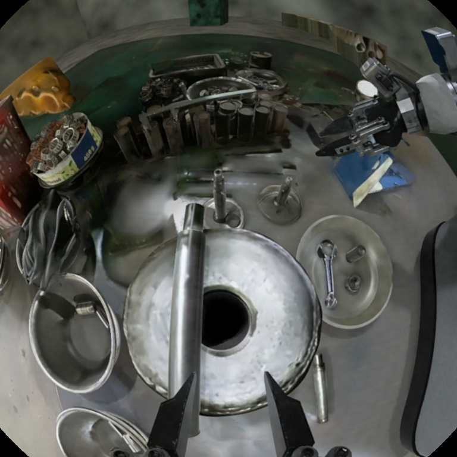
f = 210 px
how far left right up down to get on the connecting rod seen at (x=330, y=243)
I need it in cm. -> 20.7 cm right and 3.6 cm up
Give the vertical distance between the gripper's pointing direction and the long steel rod seen at (x=191, y=310) in the hand-mounted camera view. I need it in cm. -> 2.9 cm up
Along the approach direction, how far is the steel bowl seen at (x=78, y=350) past the fingertips in cm? -> approximately 18.2 cm
how far is the connecting rod seen at (x=330, y=243) in front of gripper along the direction its pointing
I need it in cm. -> approximately 29.0 cm
What's the along-axis gap between the gripper tips and the long steel rod seen at (x=191, y=310) in cm? -> approximately 3.4 cm
Does the end effector have to travel left to line up with the grey rag seen at (x=50, y=227)? -> yes
Depth estimate for the grey rag seen at (x=50, y=227), please. I need it in cm. -> approximately 31.7 cm
